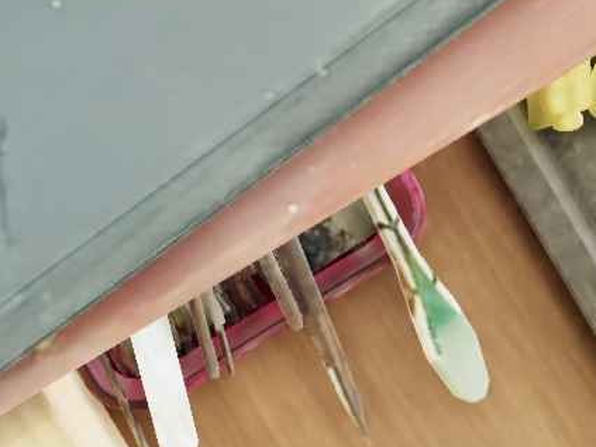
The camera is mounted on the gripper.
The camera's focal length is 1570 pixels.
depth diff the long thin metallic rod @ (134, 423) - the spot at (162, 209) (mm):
147
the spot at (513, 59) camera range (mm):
272
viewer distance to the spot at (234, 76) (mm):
246
